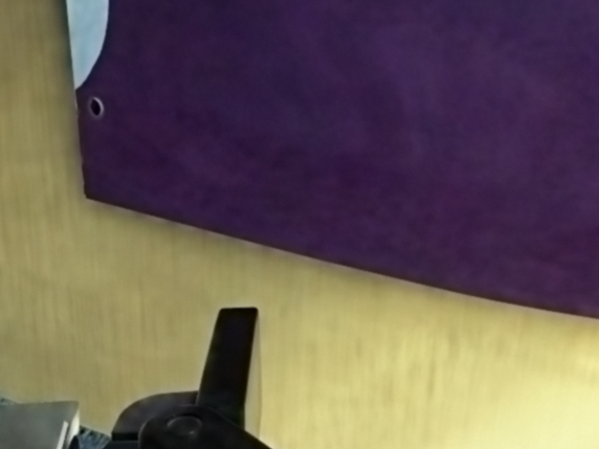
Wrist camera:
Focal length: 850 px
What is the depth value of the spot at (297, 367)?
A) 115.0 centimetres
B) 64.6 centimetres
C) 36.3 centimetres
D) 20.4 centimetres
C) 36.3 centimetres
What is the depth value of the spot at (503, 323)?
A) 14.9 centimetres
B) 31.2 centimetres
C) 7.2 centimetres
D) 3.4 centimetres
B) 31.2 centimetres
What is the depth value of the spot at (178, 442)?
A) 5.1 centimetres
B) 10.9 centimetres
B) 10.9 centimetres
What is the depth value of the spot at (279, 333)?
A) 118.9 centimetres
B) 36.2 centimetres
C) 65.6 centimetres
B) 36.2 centimetres
